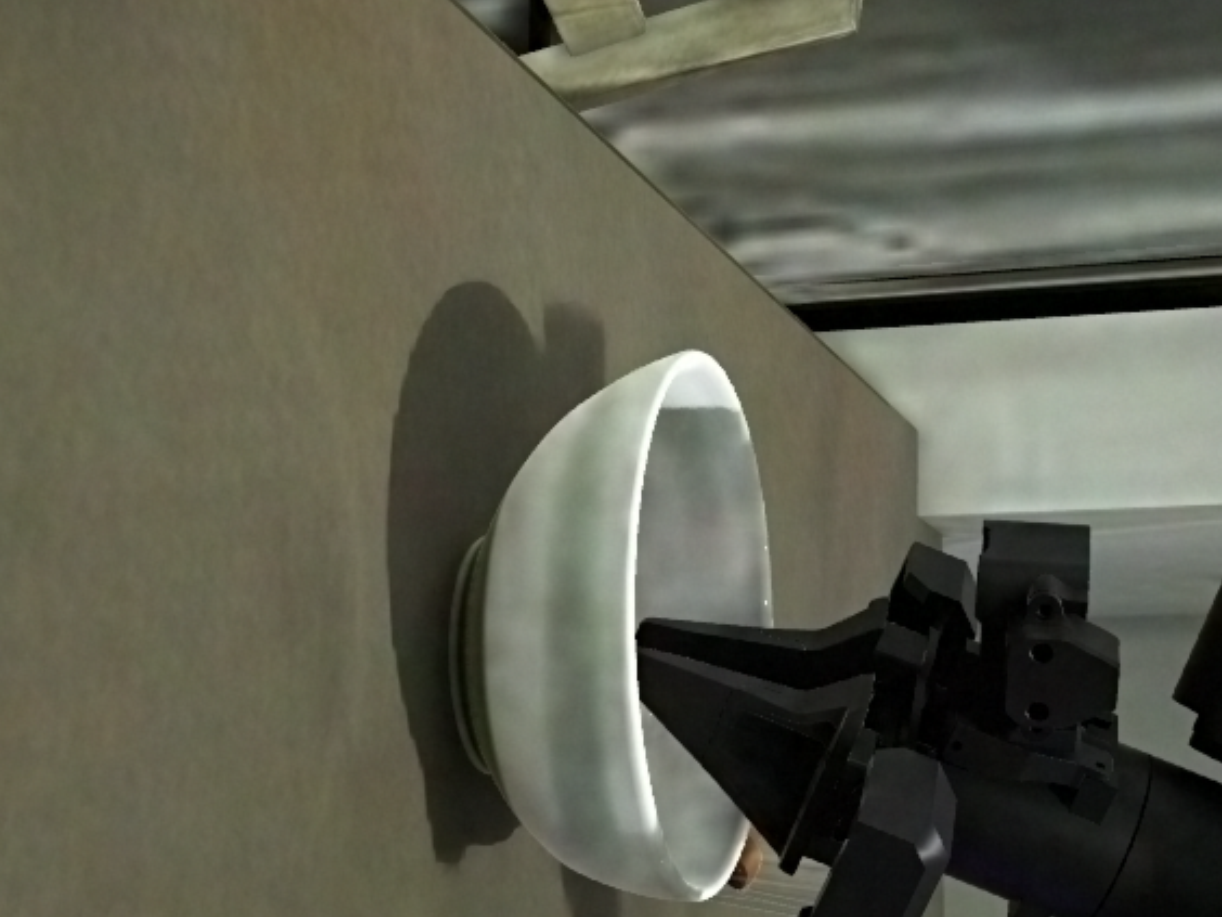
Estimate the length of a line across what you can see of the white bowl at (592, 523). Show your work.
Real size ≈ 14.6 cm
Edges: (581, 873), (640, 368)
Size in pixels = √((640 - 581)² + (873 - 368)²) = 508 px
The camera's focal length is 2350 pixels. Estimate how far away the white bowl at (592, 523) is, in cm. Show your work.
Distance = focal length × real size / size in pixels = 2350 × 14.6 / 508 = 67.5 cm
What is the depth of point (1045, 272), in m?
1.42
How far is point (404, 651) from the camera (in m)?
0.67
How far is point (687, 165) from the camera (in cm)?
146.8
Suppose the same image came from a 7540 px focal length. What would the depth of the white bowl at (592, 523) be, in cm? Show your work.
Distance = focal length × real size / size in pixels = 7540 × 14.6 / 508 = 216.7 cm
